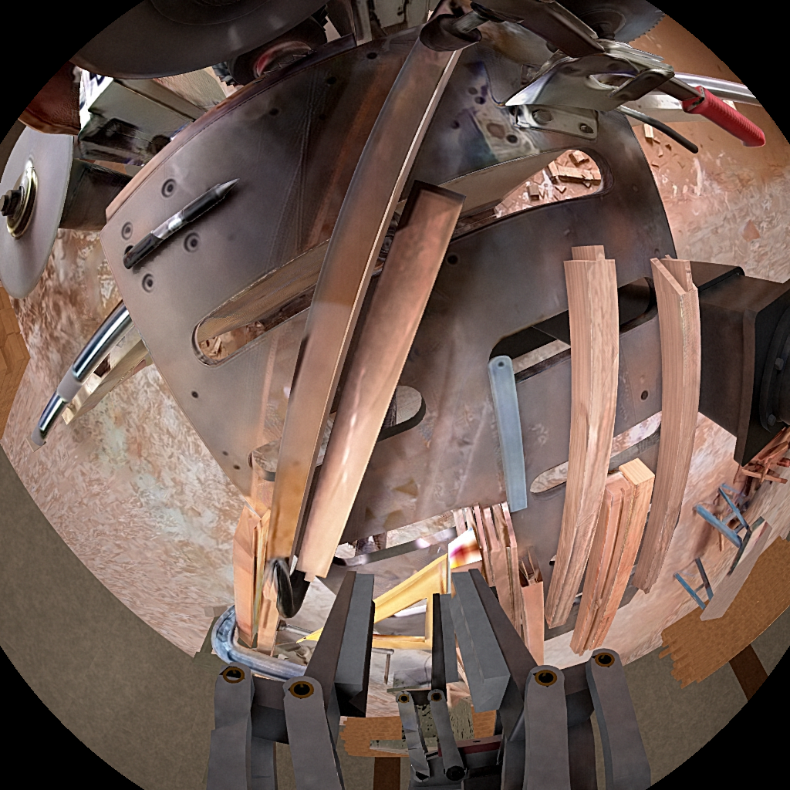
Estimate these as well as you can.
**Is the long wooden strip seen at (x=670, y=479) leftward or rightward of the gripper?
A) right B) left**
A

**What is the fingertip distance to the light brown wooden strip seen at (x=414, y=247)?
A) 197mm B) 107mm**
A

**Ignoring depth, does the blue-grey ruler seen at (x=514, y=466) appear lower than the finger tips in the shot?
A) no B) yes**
A

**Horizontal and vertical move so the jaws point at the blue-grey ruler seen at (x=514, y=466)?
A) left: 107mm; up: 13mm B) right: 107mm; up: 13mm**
B

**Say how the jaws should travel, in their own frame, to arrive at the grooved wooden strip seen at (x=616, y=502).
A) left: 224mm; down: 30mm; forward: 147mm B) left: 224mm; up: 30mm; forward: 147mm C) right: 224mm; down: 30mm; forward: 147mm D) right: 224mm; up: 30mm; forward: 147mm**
C

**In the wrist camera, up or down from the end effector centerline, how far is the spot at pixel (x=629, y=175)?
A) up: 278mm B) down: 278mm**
A

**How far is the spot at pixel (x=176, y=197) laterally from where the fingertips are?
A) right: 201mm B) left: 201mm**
B

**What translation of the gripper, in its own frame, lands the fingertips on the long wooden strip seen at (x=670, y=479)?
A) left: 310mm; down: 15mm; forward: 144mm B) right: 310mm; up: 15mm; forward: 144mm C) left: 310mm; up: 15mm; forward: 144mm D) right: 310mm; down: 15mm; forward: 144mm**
D

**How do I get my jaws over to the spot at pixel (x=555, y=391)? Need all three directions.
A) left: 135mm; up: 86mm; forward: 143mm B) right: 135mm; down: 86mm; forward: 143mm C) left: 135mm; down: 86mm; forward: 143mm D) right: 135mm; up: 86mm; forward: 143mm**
D

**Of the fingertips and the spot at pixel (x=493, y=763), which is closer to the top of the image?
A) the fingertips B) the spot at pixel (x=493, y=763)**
A

